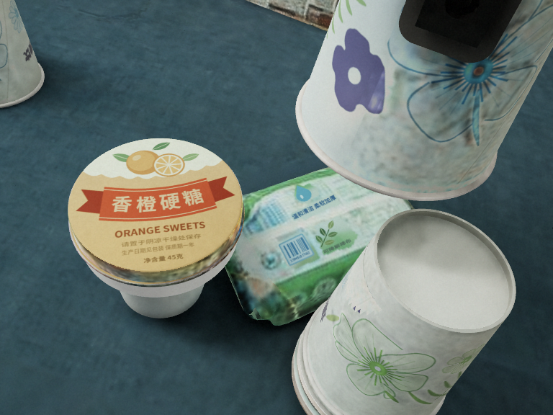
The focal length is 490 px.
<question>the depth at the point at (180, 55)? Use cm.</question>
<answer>about 42.1 centimetres</answer>
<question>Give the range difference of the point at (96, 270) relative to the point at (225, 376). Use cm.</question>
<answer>about -4.3 centimetres</answer>
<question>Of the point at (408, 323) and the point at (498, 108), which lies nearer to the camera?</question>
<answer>the point at (498, 108)</answer>
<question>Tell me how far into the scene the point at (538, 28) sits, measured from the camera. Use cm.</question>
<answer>about 11.7 centimetres</answer>
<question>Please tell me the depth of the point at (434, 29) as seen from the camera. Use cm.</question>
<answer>about 10.5 centimetres</answer>
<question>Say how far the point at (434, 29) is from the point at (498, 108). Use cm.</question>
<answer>about 4.0 centimetres</answer>
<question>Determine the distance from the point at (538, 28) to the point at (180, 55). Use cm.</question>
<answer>about 34.9 centimetres</answer>
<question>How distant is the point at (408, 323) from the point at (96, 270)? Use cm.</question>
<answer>about 12.8 centimetres</answer>
